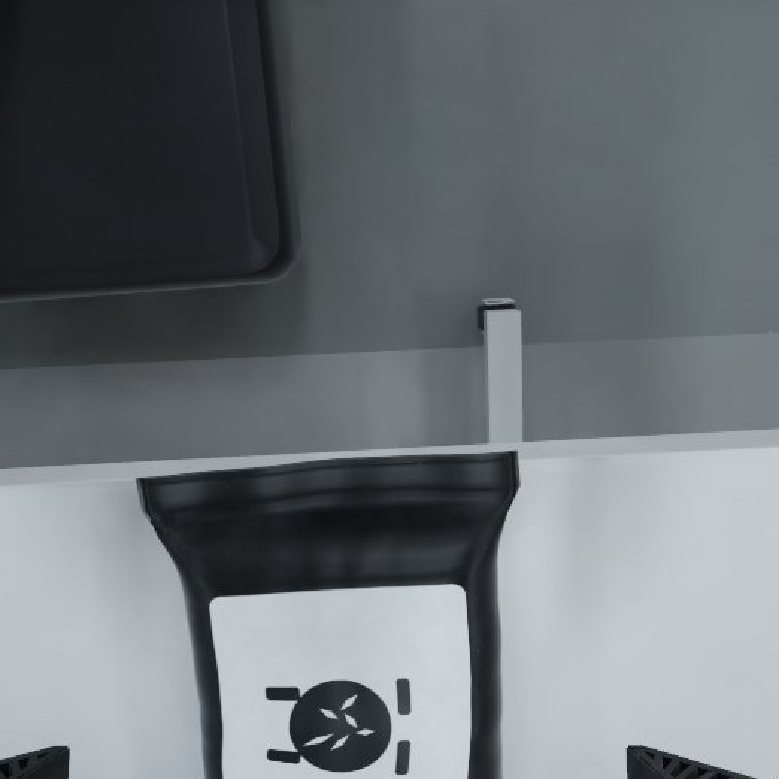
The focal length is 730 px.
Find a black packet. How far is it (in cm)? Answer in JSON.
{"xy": [287, 627], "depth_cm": 15.3}
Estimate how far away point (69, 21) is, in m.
0.670
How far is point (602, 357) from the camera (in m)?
0.920
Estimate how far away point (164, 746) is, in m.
0.192
